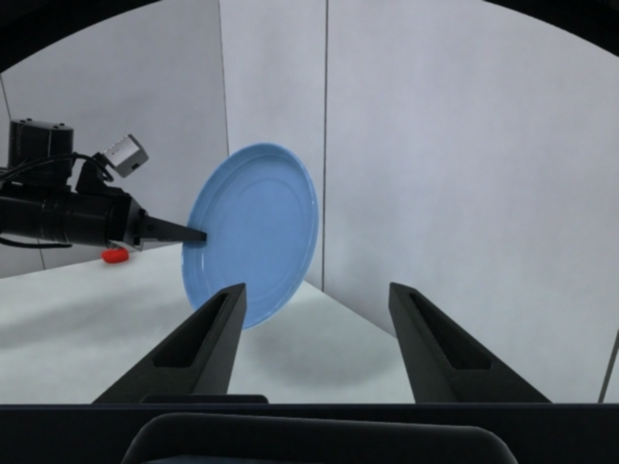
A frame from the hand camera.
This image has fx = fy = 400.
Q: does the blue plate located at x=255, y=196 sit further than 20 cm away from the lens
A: Yes
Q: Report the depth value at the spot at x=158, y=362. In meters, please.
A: 0.085 m
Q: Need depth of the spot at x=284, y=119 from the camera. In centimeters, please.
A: 69.0 cm
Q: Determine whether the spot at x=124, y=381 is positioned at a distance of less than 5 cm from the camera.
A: No
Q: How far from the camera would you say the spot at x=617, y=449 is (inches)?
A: 1.8 in
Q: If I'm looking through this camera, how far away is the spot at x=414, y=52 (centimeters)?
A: 44.0 cm
